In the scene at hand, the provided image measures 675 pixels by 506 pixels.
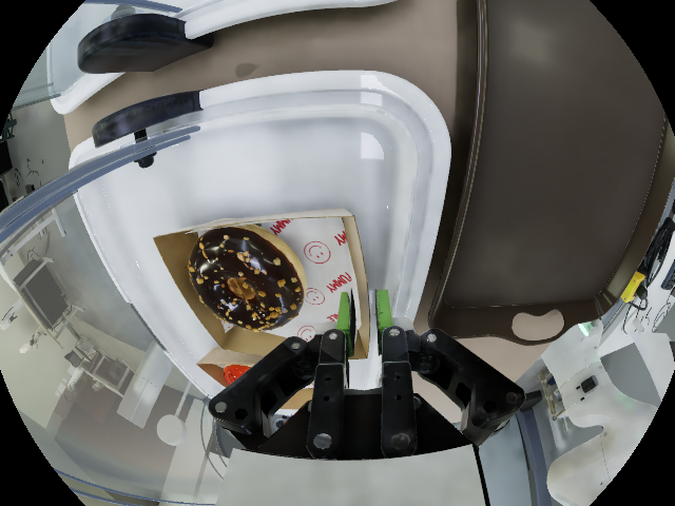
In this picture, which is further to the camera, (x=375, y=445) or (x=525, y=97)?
(x=525, y=97)

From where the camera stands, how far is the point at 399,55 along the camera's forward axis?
3.99 inches

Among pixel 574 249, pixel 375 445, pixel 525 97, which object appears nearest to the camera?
pixel 375 445

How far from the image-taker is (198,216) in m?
0.166

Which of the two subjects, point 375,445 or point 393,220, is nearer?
point 375,445

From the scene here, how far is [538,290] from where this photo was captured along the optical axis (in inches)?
7.13

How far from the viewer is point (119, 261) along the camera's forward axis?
18.7 cm

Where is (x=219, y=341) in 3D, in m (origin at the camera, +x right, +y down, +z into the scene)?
(-0.114, 0.085, 0.209)

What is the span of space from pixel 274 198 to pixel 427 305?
0.156 metres

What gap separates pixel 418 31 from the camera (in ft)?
0.298

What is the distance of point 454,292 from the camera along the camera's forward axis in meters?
0.189

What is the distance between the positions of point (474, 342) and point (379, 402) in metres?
0.211

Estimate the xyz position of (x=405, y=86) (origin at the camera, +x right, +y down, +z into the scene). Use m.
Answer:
(0.030, -0.073, 0.088)

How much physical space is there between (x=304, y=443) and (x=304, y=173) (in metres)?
0.138

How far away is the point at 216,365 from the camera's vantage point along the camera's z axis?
274 millimetres

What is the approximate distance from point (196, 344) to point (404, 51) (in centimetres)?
37.8

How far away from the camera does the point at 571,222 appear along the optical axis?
0.452 feet
